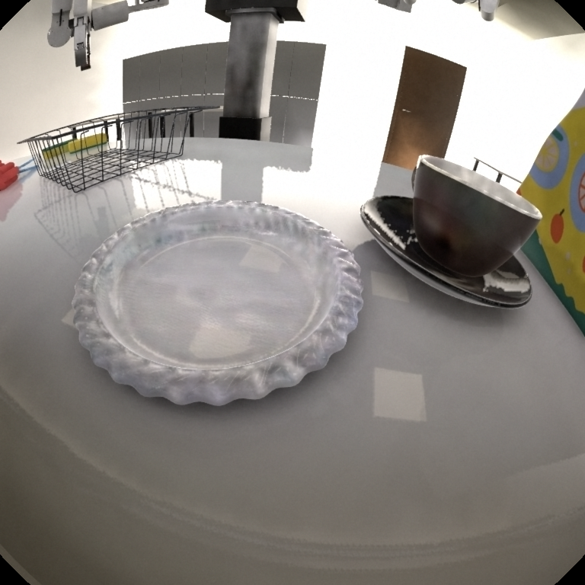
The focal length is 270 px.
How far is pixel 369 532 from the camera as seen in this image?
0.064 m

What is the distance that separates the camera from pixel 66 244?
0.546ft

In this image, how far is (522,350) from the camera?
13.4cm

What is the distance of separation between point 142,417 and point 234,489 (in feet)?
0.147

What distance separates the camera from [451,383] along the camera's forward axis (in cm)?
11.4

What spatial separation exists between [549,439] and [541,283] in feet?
0.691

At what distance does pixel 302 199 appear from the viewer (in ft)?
0.864

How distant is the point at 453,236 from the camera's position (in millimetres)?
151

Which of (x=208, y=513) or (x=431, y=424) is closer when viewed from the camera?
(x=208, y=513)

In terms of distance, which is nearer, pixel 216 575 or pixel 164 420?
pixel 216 575

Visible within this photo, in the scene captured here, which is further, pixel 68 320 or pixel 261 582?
pixel 68 320

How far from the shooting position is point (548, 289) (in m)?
0.207

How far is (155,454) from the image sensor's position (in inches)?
3.03

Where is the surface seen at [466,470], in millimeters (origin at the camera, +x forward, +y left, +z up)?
(79, -73, -75)

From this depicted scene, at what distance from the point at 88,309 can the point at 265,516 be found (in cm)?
10.8

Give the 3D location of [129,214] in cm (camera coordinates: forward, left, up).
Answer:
(21.0, 15.0, 7.2)

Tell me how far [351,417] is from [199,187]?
0.882 feet
